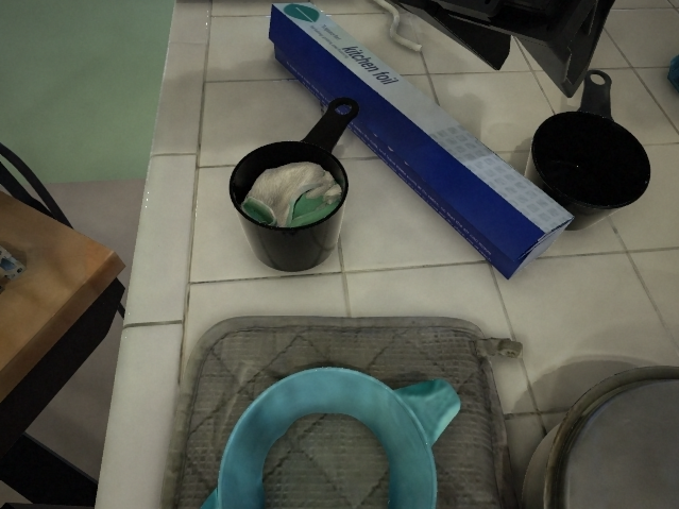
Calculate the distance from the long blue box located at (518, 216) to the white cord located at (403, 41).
roughly 10.8 inches
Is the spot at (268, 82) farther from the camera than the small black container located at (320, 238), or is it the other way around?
the spot at (268, 82)
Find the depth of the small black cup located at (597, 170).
roughly 14.6 inches
